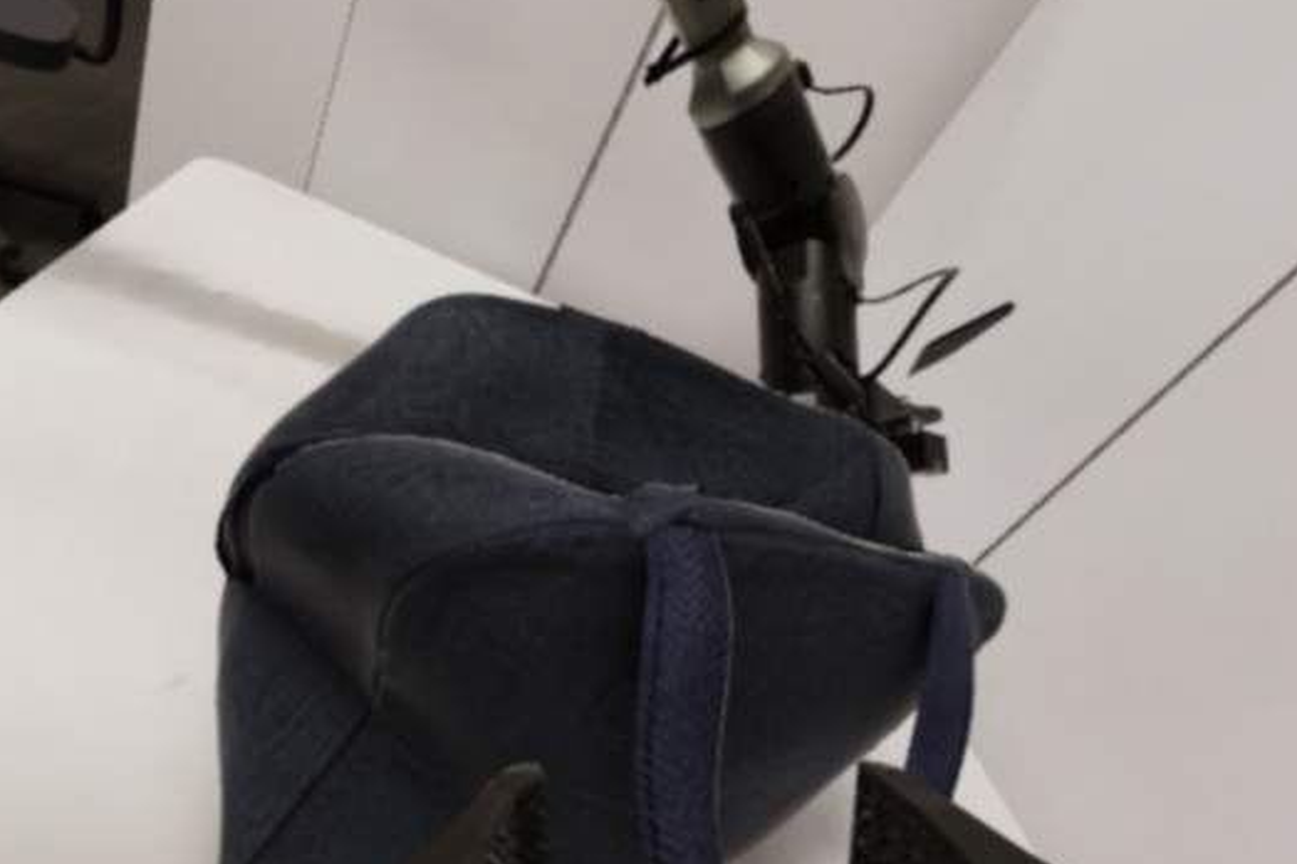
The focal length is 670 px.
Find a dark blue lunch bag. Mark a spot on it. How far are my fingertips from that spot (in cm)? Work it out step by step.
Where the fingertips would meet: at (697, 823), depth ≈ 10.3 cm
Dark blue lunch bag: at (647, 573), depth ≈ 13.9 cm
Ahead = object depth − fingertip depth = 13.9 − 10.3 = 3.6 cm
Right of the fingertips ≈ -0.8 cm
Down from the fingertips ≈ -3.5 cm
Straight-line distance = √(ahead² + right² + down²) = √(3.6² + (-0.8)² + (-3.5)²) = 5.1 cm
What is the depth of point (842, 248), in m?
0.366
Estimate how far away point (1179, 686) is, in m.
0.377
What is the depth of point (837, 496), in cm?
22.8
